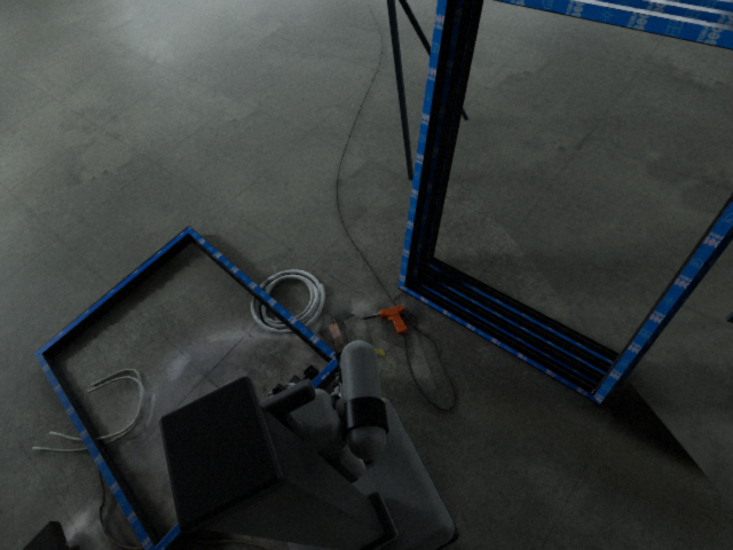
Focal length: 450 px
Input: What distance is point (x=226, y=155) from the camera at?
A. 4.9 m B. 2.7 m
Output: B
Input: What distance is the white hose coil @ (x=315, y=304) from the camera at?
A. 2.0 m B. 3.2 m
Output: A
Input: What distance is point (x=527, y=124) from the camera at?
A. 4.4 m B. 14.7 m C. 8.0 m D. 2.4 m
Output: D
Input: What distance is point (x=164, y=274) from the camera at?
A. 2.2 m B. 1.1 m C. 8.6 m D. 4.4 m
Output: A
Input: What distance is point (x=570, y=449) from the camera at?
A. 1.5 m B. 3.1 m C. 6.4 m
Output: A
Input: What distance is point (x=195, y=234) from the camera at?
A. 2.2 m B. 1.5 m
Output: A
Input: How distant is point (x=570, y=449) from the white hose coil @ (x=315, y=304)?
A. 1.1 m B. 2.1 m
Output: A
